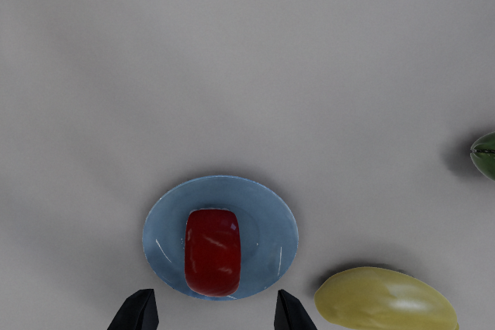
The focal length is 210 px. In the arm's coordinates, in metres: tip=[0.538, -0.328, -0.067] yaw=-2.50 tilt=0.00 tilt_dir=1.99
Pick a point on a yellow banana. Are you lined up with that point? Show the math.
Yellow banana: at (364, 300)
Where the gripper would land: (213, 282)
Error right in the picture ≈ 0.086 m
Error up in the picture ≈ -0.020 m
Picture right, in the arm's axes = (cos(yaw), sin(yaw)) = (cos(-2.50), sin(-2.50)) = (-0.801, -0.598)
Picture up, in the arm's axes = (-sin(yaw), cos(yaw)) = (0.598, -0.801)
Move = error right × picture right + error up × picture up = 0.086 × (-0.801, -0.598) + (-0.020) × (0.598, -0.801) = (-0.081, -0.035) m
New position = tip + move = (0.538, -0.328) + (-0.081, -0.035) = (0.457, -0.363) m
Length of the move = √((-0.081)² + (-0.035)²) = 0.088 m
Lined up (within 0.02 m)? 0.088 ≥ 0.02, so no
